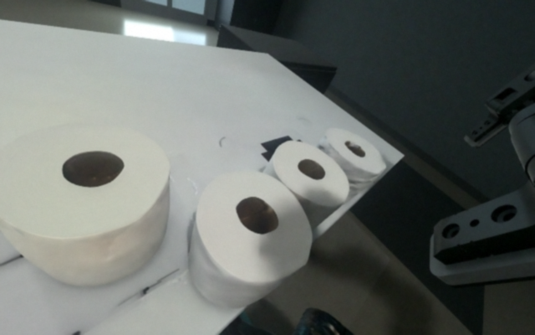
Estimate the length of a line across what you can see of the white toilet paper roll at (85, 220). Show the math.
True size ≈ 15.9 cm
Opposite edges: (85, 123), (85, 286)
Apparent size = 286 − 123 = 163 px
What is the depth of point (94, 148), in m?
0.201
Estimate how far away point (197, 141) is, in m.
0.410
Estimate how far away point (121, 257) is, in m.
0.181
